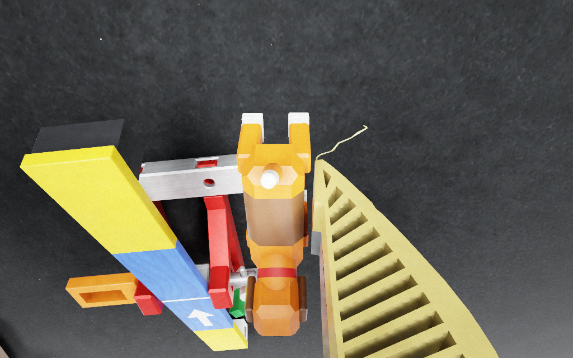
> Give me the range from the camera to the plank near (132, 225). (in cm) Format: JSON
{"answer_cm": 13.9}
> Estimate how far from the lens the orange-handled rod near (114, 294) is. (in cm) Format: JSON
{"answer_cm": 21.2}
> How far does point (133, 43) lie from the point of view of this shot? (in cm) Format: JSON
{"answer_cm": 15.9}
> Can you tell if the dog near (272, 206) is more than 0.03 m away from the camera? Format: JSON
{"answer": true}
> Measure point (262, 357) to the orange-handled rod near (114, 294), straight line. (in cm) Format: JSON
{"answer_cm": 17.4}
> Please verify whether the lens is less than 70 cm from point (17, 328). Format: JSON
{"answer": true}
